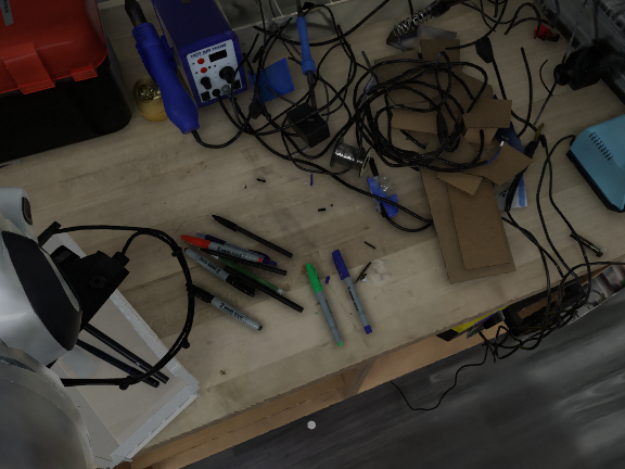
the light blue soldering station at column 621, row 156 distance from lens:
29.0 inches
point column 506, row 442 depth value:
58.6 inches
the cardboard sheet at column 468, row 211 camera range:
29.5 inches
the blue hot air gun handle at column 186, row 121 depth estimate:
31.0 inches
